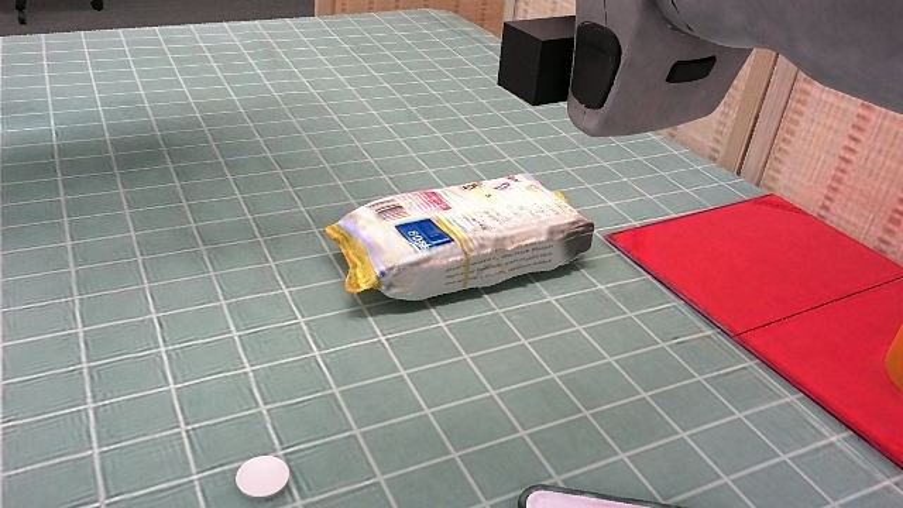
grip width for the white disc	2.9 centimeters
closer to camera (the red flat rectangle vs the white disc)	the white disc
